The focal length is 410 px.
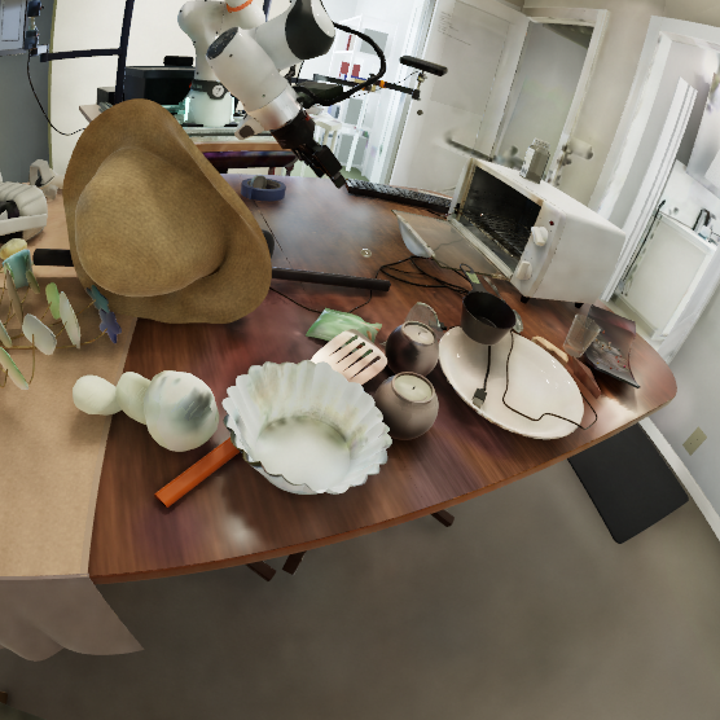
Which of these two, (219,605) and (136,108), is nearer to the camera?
(136,108)

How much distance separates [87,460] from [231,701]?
814mm

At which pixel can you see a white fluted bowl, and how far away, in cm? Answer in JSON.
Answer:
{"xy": [307, 403], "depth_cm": 42.1}

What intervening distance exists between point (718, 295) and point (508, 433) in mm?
1882

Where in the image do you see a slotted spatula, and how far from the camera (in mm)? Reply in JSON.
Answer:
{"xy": [337, 365], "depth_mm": 480}

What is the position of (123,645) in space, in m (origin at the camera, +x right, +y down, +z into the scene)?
(-0.249, 0.314, 0.320)

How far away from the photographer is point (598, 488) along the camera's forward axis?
4.867 feet

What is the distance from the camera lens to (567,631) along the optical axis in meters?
0.995

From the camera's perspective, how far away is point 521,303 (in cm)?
77.4

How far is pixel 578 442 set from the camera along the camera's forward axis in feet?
1.619

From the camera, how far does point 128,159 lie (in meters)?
0.371

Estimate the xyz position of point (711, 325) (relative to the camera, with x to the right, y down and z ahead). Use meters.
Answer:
(1.726, -0.145, 1.506)

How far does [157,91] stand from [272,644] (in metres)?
1.621

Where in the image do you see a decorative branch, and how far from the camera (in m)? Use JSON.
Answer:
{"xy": [109, 323], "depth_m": 0.401}

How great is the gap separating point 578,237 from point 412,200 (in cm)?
53.6

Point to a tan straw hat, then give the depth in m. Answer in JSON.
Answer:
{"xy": [122, 200], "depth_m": 0.356}

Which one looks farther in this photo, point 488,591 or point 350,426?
point 488,591

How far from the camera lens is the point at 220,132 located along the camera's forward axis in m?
1.023

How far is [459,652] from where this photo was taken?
919 millimetres

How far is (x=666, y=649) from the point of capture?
93.4 centimetres

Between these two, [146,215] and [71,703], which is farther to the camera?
[71,703]
